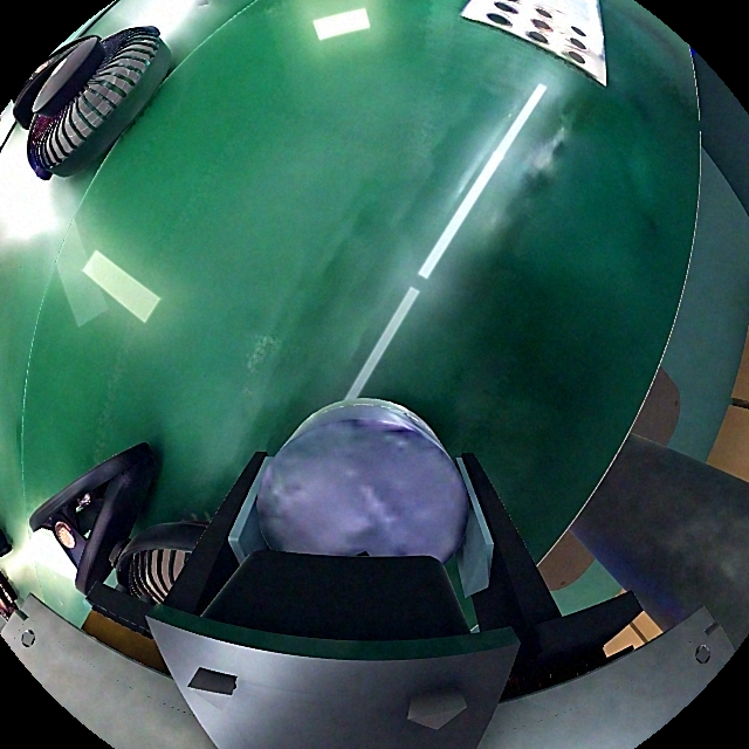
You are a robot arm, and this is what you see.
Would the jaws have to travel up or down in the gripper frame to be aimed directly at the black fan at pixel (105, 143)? up
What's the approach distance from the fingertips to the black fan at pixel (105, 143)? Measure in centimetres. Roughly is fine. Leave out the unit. 9
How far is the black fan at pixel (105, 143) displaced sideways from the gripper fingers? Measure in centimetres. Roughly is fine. 19 to the left
